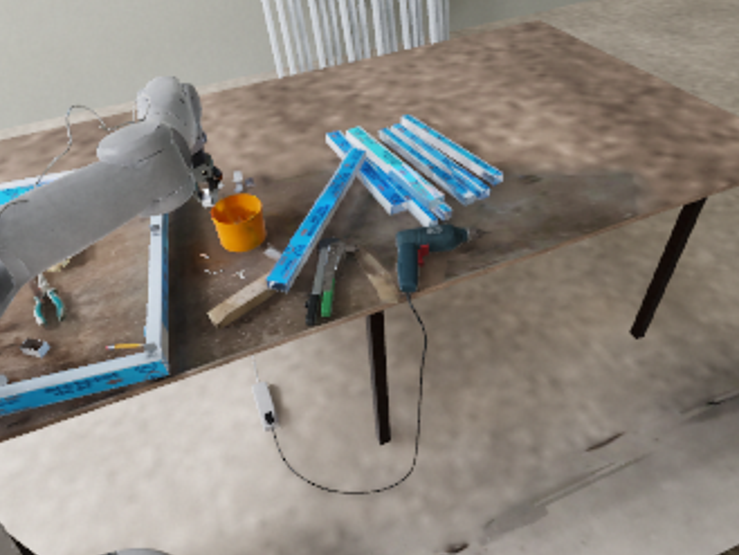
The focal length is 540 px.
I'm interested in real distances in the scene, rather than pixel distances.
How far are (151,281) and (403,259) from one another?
54.0 cm

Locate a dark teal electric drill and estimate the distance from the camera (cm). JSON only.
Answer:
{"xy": [409, 248], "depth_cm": 118.1}

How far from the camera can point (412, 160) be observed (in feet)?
4.90

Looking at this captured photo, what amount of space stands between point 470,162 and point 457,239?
34.7 cm

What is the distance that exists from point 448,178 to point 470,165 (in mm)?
103

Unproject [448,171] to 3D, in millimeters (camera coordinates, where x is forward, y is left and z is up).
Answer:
(1434, -214, 288)

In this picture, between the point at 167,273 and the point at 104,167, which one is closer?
the point at 104,167

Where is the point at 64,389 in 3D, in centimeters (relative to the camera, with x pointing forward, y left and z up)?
(97.7, 55.3, -20.1)

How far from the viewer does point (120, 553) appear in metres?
1.28

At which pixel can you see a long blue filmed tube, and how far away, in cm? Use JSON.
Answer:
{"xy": [347, 169], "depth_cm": 140.7}

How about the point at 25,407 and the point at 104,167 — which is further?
the point at 25,407

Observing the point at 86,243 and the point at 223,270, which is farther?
the point at 223,270

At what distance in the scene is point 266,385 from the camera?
1.94m

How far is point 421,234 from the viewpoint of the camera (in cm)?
119.9

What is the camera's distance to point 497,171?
4.607 feet

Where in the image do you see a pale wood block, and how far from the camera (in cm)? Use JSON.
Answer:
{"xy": [232, 313], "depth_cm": 110.2}

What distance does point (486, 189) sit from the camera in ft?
4.43

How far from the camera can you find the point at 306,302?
1.12m

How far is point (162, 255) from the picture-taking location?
47.67 inches

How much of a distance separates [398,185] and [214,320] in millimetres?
588
